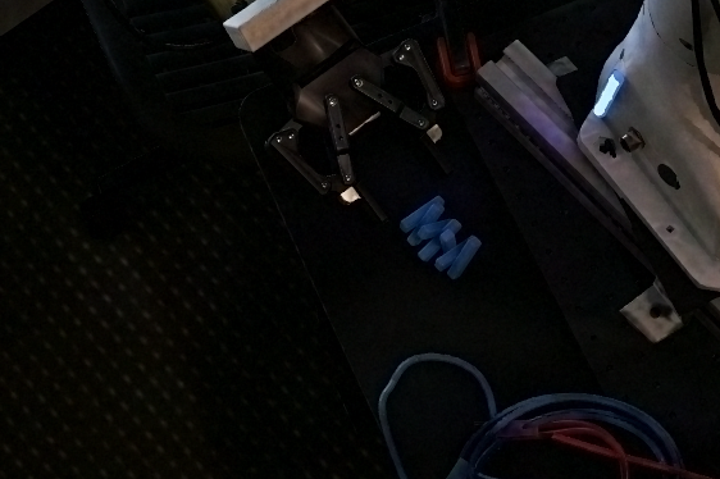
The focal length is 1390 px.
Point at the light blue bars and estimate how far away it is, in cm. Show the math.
Location: (461, 259)
Edges: (416, 211), (465, 267)
Size in pixels = √((465 − 416)² + (267 − 211)²) = 74 px
Physical size ≈ 5.8 cm
Distance from the camera = focal length × physical size ÷ size in pixels = 1390 × 5.8 ÷ 74 = 108.9 cm
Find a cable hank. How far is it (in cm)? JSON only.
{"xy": [536, 405], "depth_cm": 99.9}
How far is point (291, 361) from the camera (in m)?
1.759
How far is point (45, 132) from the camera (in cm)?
187.4
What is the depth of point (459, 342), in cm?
105.0
